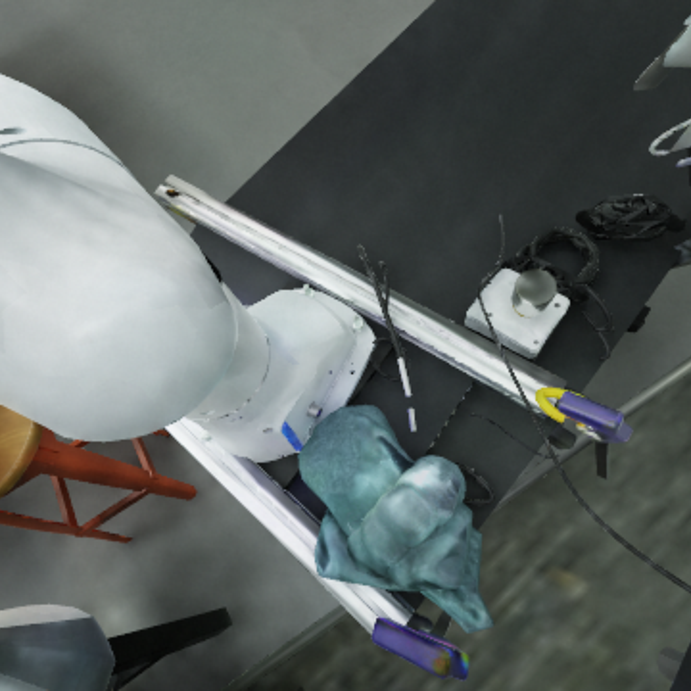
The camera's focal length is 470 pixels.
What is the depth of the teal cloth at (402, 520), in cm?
45.2
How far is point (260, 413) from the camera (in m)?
0.441
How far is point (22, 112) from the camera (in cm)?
23.6
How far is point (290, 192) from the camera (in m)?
0.705
